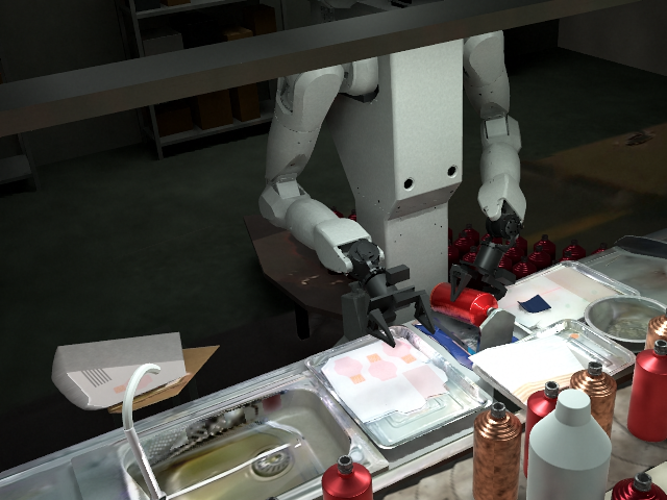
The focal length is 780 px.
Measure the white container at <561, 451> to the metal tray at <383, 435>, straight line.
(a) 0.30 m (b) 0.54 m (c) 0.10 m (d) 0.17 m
(b) 0.54 m
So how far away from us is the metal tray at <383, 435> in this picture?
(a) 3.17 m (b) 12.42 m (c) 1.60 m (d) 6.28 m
(c) 1.60 m
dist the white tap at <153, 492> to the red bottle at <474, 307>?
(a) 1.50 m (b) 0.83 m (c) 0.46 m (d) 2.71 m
(b) 0.83 m
